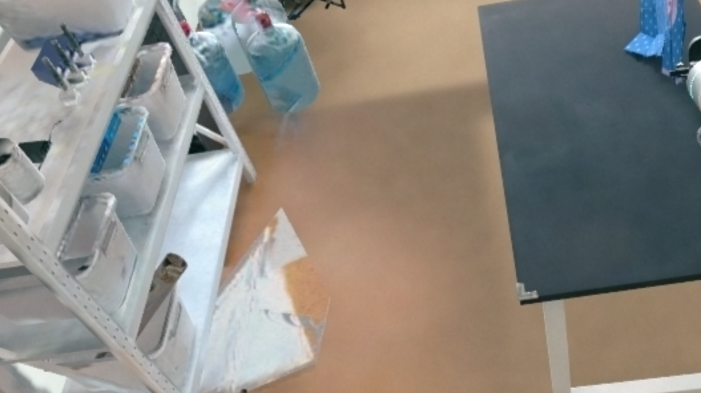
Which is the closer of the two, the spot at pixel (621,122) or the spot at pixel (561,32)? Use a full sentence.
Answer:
Measured from the camera, the closer of the spot at pixel (621,122) and the spot at pixel (561,32) is the spot at pixel (621,122).
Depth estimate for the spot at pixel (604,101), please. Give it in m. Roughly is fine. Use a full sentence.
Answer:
Seen from the camera, the spot at pixel (604,101) lies at a depth of 1.9m.
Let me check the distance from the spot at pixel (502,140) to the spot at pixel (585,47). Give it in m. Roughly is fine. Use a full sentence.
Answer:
Measured point to point, the spot at pixel (502,140) and the spot at pixel (585,47) are 0.5m apart.
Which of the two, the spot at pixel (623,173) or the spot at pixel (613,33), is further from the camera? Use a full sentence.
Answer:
Between the spot at pixel (623,173) and the spot at pixel (613,33), the more distant from the lens is the spot at pixel (613,33).
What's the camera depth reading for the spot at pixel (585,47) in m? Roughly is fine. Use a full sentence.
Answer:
In this image, the depth of the spot at pixel (585,47) is roughly 2.1m.
